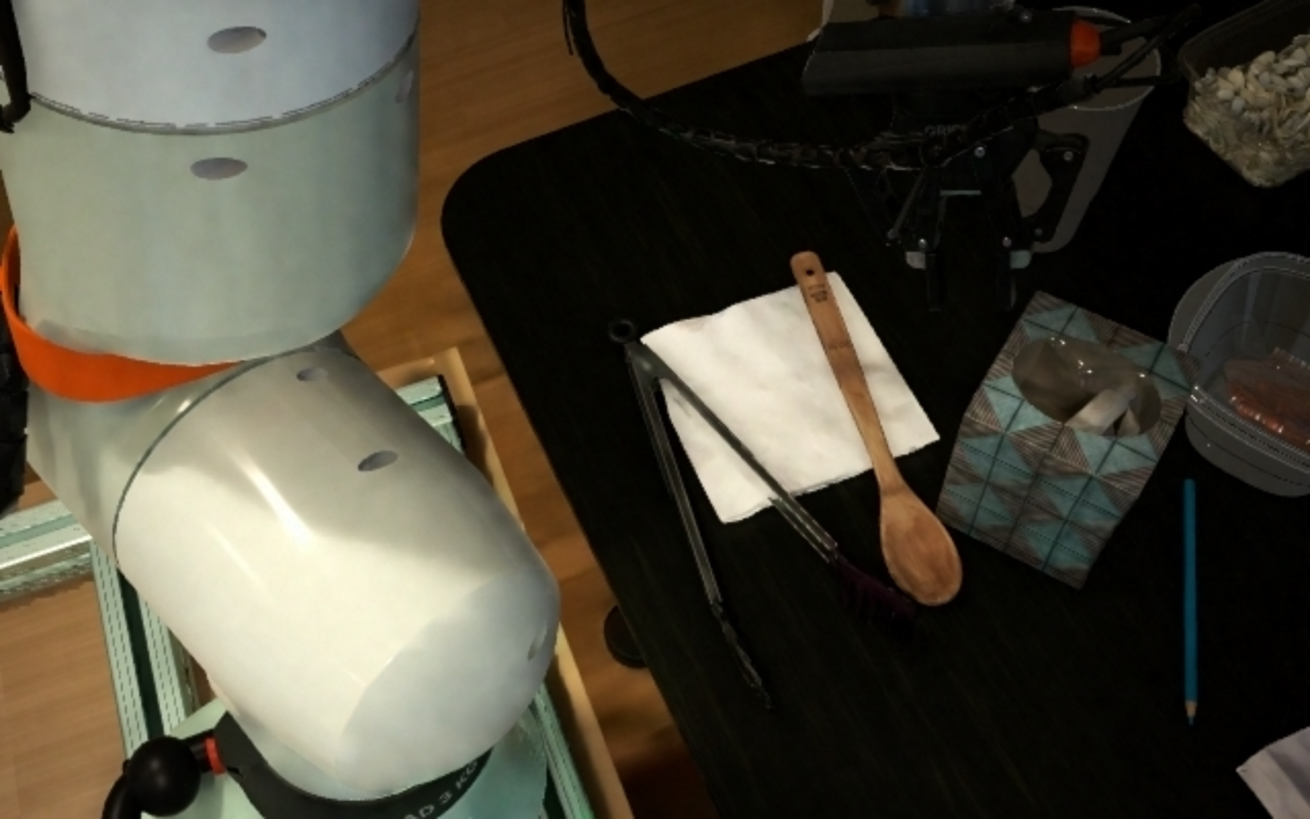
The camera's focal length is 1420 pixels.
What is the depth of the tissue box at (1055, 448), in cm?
93.6
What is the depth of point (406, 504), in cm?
43.5
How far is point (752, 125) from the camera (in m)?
1.166
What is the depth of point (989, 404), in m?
0.855
